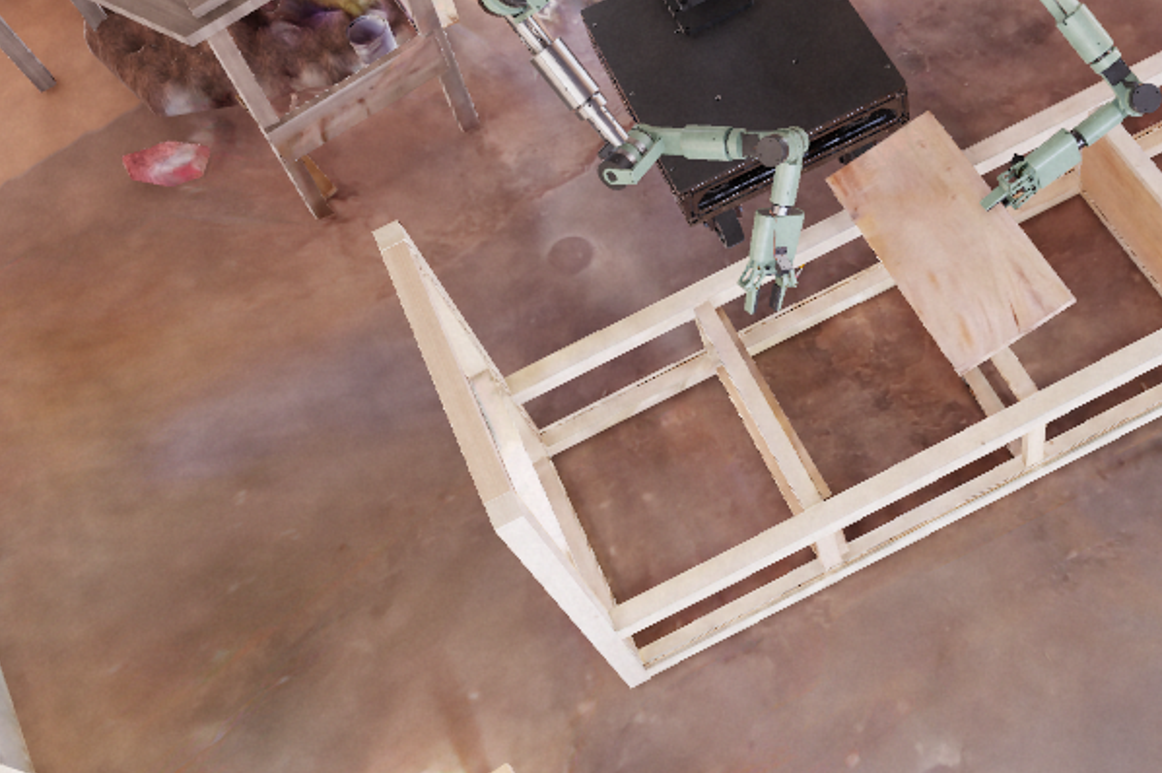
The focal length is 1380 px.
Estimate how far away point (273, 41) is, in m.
3.673
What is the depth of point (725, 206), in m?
2.961
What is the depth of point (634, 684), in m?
2.753
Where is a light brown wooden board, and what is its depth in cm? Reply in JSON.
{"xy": [990, 284], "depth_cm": 259.1}
